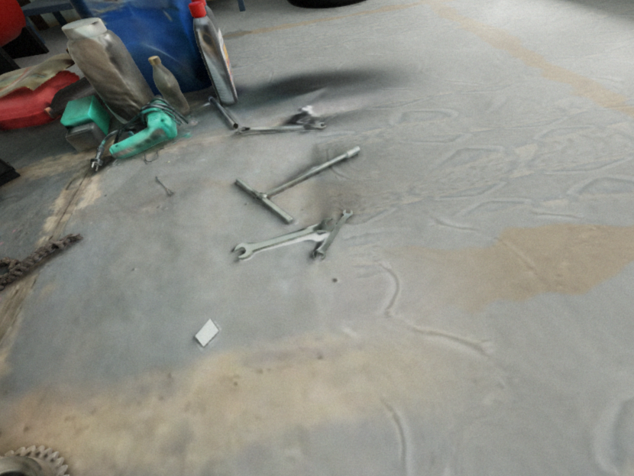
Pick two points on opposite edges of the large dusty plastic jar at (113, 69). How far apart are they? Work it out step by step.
Actual span ~ 13.6 cm
Edges: (92, 85), (131, 57)
Span in the image = sqrt((131 - 92)**2 + (85 - 57)**2) = 48 px
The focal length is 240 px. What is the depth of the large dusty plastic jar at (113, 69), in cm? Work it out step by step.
Distance from the camera = focal length * actual span / span in the image = 240 * 13.6 / 48 = 68.0 cm
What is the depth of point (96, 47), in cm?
62.1
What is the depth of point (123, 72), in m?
0.673
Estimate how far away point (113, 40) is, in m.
0.643
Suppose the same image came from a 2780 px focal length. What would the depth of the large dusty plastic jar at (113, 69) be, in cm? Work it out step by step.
Distance from the camera = focal length * actual span / span in the image = 2780 * 13.6 / 48 = 787.7 cm
